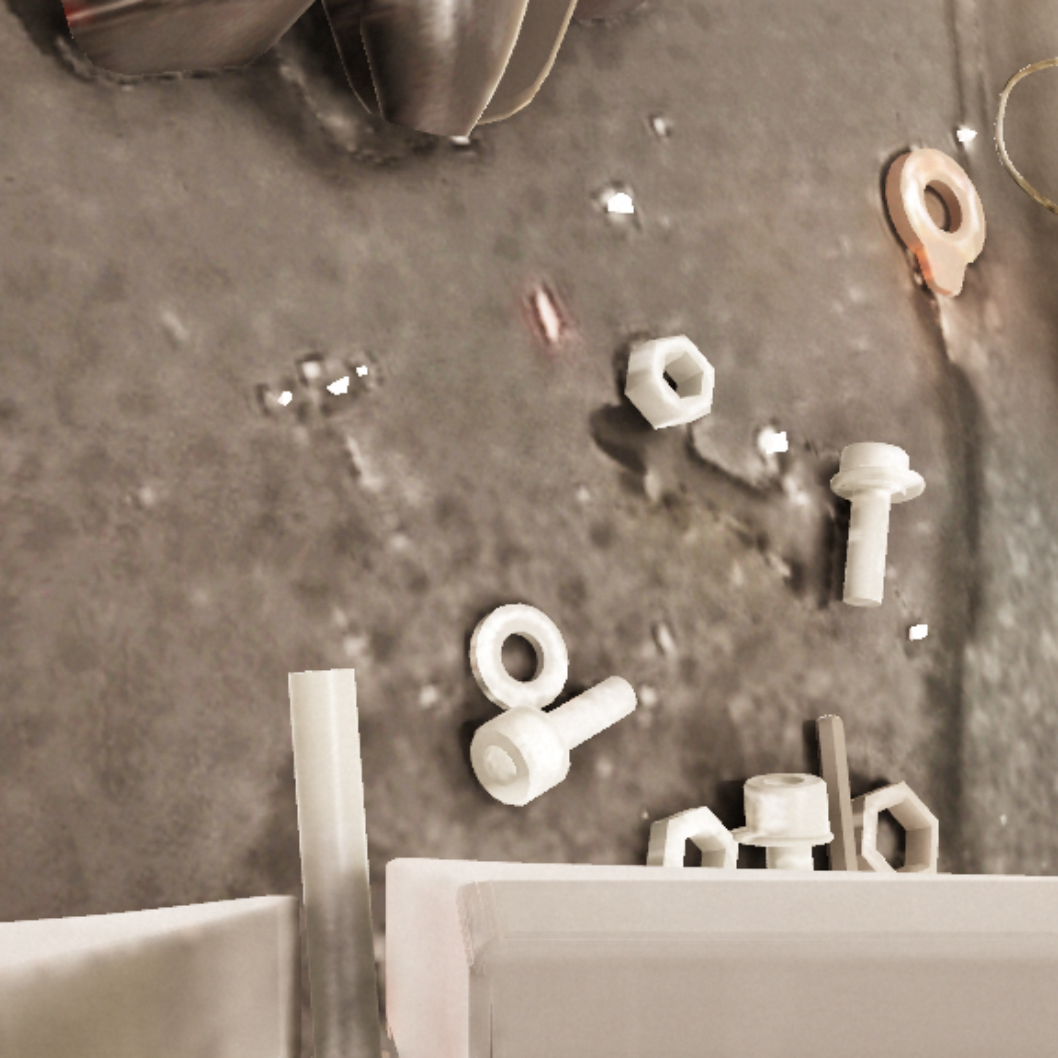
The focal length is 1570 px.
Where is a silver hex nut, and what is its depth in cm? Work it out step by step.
Location: (667, 408)
Opposite edges: (662, 338), (676, 424)
Apparent size = √((676 − 662)² + (424 − 338)²) = 87 px
Actual size ≈ 1.1 cm
Depth = focal length × actual size ÷ apparent size = 1570 × 1.1 ÷ 87 = 19.9 cm
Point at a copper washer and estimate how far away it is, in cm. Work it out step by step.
Location: (941, 259)
Opposite edges: (907, 152), (964, 266)
Apparent size = √((964 − 907)² + (266 − 152)²) = 127 px
Actual size ≈ 1.9 cm
Depth = focal length × actual size ÷ apparent size = 1570 × 1.9 ÷ 127 = 23.5 cm
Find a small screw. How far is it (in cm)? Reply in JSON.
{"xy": [799, 825], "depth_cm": 18.2}
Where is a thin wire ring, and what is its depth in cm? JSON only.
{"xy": [1044, 202], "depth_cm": 24.7}
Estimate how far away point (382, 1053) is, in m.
0.114
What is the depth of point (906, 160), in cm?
23.5
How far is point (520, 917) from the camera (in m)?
0.037
